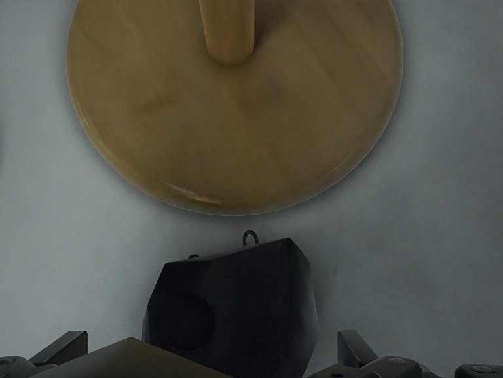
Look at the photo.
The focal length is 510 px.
Operator: What do the fingertips have to move, sideways, up/down and forward/back, to reach the surface at (27, 278)?
Options: left: 90 millimeters, then up: 19 millimeters, then forward: 52 millimeters | right: 90 millimeters, then up: 19 millimeters, then forward: 52 millimeters
Robot: left: 90 millimeters, then up: 19 millimeters, then forward: 52 millimeters
Operator: How far is the surface at (448, 178) beyond where the jaws currently end, along the gripper axis?
Options: 30 millimeters | 60 millimeters | 8 millimeters | 15 millimeters
Robot: 60 millimeters
Operator: The surface at (448, 178) — how much sideways and how much up or down to line up?
Options: left: 106 millimeters, then down: 65 millimeters | left: 106 millimeters, then up: 65 millimeters | right: 106 millimeters, then up: 65 millimeters | right: 106 millimeters, then down: 65 millimeters
Robot: right: 106 millimeters, then up: 65 millimeters
Operator: In the wrist cam, what up/down offset separates the end effector's pointing axis from the surface at (109, 121)?
Options: down: 91 millimeters | up: 91 millimeters
Robot: up: 91 millimeters
Operator: what's the side-to-side gap from the fingers to the surface at (109, 121)
Options: left: 54 millimeters | right: 54 millimeters
Robot: left: 54 millimeters
Operator: Where along the depth axis is the surface at (109, 121), counting from the camera?
Options: 238 millimeters | 137 millimeters | 414 millimeters
Robot: 238 millimeters
